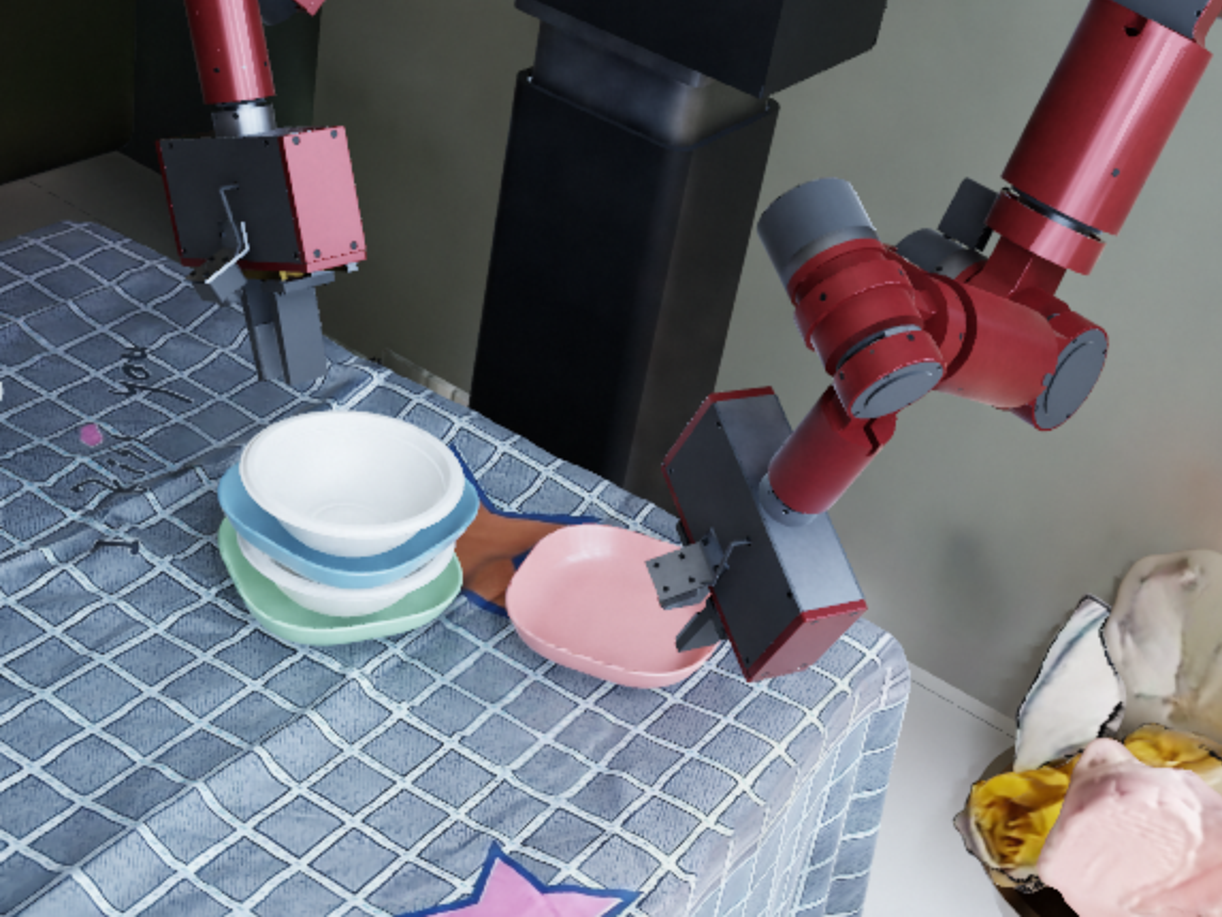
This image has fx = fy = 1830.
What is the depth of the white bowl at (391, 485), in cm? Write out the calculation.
Physical span ≈ 13.6 cm
Edges: (243, 484), (464, 484)
Span in pixels = 464 - 243 = 221 px
Depth = focal length * physical span / span in pixels = 1830 * 13.6 / 221 = 112.6 cm
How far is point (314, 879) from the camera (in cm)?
101.3
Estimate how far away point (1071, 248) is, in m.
1.16
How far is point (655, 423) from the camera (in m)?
1.57
